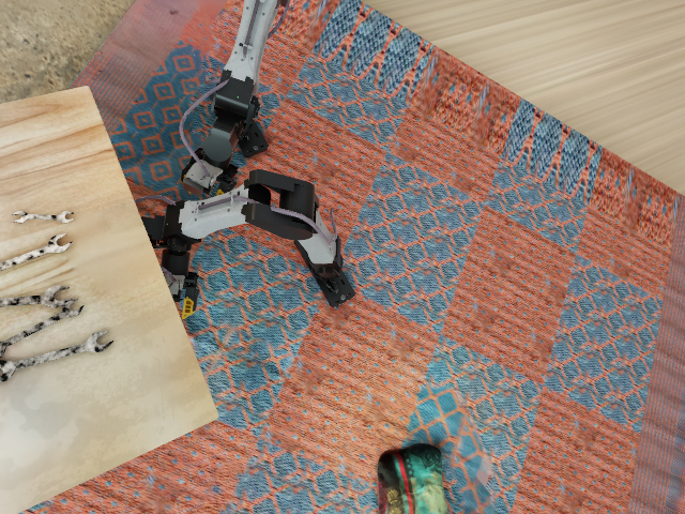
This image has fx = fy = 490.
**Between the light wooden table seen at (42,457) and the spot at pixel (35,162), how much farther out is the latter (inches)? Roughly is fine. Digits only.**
4

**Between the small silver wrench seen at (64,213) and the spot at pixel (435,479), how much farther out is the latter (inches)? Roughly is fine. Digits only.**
12

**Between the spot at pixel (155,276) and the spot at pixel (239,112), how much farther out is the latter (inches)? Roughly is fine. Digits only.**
7

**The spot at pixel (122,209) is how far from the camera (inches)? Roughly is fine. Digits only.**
34

